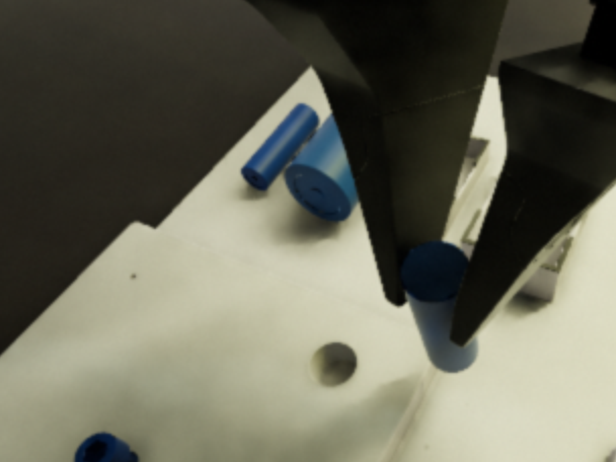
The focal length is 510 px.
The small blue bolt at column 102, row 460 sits 158mm from the camera.
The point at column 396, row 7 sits 90mm from the camera.
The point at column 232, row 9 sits 403mm from the camera.
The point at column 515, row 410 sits 158mm from the camera.
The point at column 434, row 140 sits 110mm from the camera.
